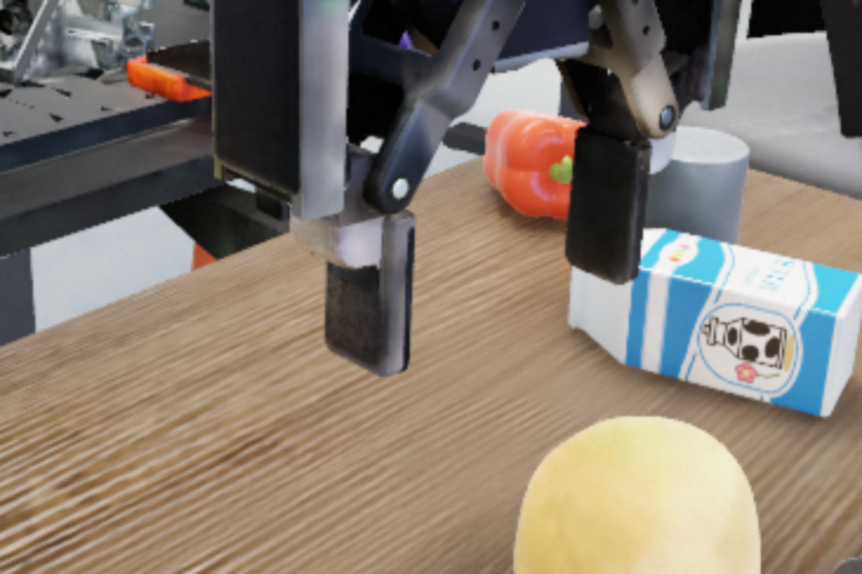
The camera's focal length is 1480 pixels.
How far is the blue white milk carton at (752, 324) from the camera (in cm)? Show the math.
Physical size ~ 10.8 cm
Edges: (570, 282), (854, 348)
Apparent size = sqrt((854 - 570)**2 + (348 - 282)**2) = 292 px
Depth = focal length * physical size / apparent size = 1480 * 10.8 / 292 = 54.7 cm
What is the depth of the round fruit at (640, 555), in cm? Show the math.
Physical size ~ 6.1 cm
Edges: (514, 555), (760, 555)
Apparent size = 760 - 514 = 246 px
Depth = focal length * physical size / apparent size = 1480 * 6.1 / 246 = 36.7 cm
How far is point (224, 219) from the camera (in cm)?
68.4
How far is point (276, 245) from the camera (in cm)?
61.7
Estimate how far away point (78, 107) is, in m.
0.665
